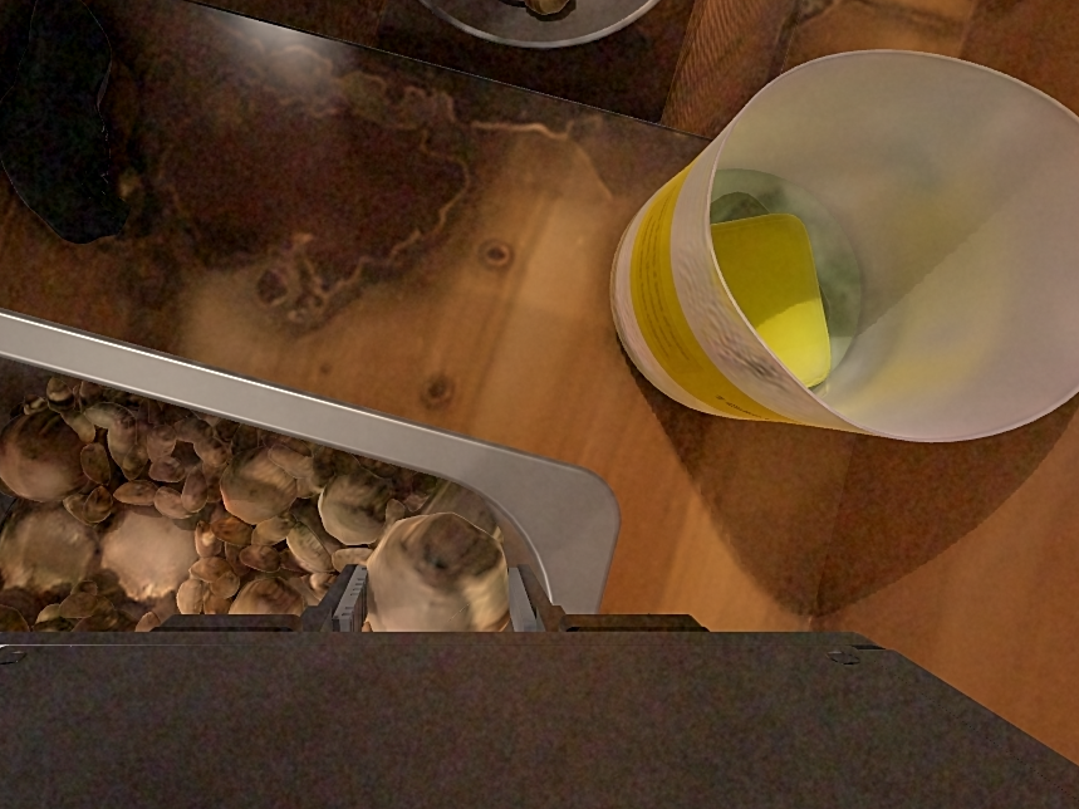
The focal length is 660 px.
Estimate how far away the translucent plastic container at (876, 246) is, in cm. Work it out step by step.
Actual size ≈ 16.0 cm
Edges: (853, 431), (902, 50)
Size in pixels = √((902 - 853)² + (431 - 50)²) = 384 px
Depth = focal length × actual size / size in pixels = 660 × 16.0 / 384 = 27.5 cm
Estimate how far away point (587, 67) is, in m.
0.637
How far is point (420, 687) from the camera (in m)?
0.090
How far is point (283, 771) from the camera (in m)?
0.071
